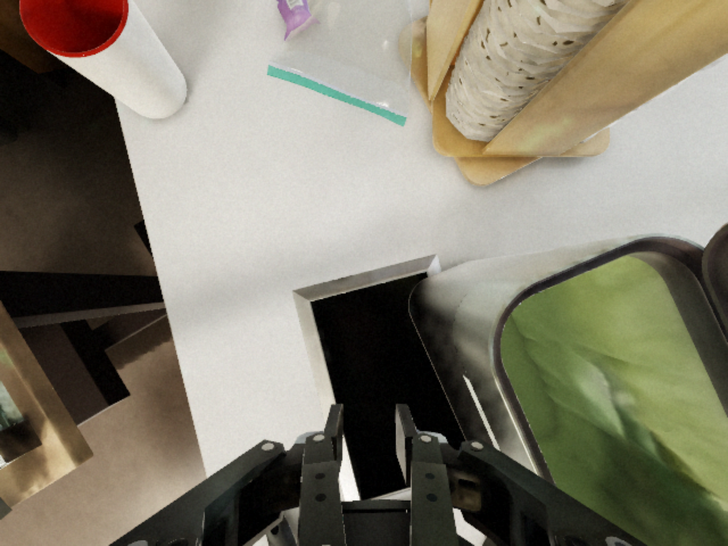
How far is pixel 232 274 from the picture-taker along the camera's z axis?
0.35 m

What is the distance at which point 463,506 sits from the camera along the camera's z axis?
10.7 centimetres

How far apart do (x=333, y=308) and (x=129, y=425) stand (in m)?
1.25

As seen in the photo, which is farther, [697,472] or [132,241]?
[132,241]

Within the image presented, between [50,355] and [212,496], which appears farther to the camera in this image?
[50,355]

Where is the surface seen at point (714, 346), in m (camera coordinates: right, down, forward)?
(0.192, 0.040, 0.155)

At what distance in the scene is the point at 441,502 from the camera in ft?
0.26

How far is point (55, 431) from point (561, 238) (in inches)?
27.67

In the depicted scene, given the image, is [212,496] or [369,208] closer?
[212,496]

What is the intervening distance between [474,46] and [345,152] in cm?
17.0

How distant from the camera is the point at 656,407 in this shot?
209 mm

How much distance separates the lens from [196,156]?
350 millimetres

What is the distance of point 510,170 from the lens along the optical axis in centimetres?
35.6

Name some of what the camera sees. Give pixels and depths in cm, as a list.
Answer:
- clear plastic bag [379,36]: 32.5 cm
- purple wrapper [292,8]: 34.3 cm
- white red mug [130,43]: 25.5 cm

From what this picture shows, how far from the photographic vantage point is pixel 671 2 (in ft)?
0.50

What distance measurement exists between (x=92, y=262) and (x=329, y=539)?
157.5 cm

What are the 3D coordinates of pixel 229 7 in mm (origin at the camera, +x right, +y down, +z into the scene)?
(-169, -334, 356)

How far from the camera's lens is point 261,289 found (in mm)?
349
